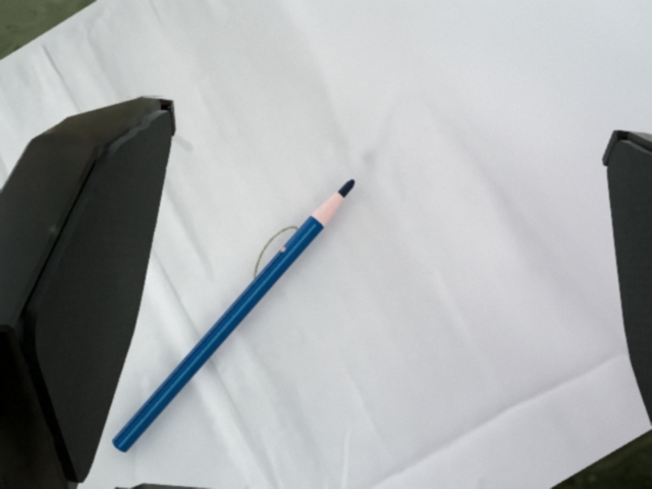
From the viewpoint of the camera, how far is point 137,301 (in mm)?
94

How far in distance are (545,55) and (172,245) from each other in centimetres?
16.4

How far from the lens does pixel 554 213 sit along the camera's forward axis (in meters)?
0.28

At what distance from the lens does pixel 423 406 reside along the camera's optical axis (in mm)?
269

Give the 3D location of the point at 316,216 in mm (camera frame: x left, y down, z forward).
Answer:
(4, -11, 276)

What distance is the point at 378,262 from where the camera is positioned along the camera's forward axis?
278 mm

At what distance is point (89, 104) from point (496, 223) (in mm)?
168

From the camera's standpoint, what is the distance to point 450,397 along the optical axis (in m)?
0.27

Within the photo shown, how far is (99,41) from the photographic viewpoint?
0.30 metres

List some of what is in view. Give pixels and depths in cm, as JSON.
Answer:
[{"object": "blue pencil", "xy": [206, 347], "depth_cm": 26.9}]

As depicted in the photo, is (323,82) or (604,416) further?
(323,82)

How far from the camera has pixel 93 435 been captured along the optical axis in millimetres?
80

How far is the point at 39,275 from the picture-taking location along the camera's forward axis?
0.06m

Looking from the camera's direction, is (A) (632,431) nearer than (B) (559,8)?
Yes

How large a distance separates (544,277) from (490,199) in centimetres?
3.6

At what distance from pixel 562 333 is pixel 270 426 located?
0.11 meters

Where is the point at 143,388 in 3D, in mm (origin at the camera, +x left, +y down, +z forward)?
(69, 54, 275)
